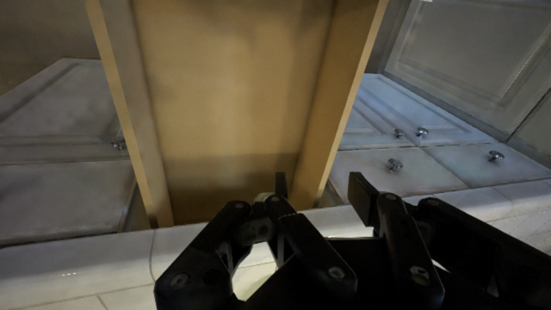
Which way is the spot at (131, 65) from the gripper, left or right? -> For the spot at (131, 65), it's left.
Determine if the end effector, advanced 40 centimetres along its pointing direction, would still be short of the spot at (323, 40). -> Nope.
how far do I still have to push forward to be even with the spot at (354, 153) -> The spot at (354, 153): 35.3 centimetres.
Before approaching the spot at (323, 40), how far must I move horizontally and vertically to be lined up? -> The offset is 4.7 centimetres to the right and 12.8 centimetres up.
Estimate how much forward motion is left before the fingertips draw even with the spot at (131, 65). -> 13.0 centimetres or so.
In the picture from the camera on the wrist, what's the up/down difference between the spot at (131, 65) and the gripper's direction line? -> Target offset 8.6 centimetres up.
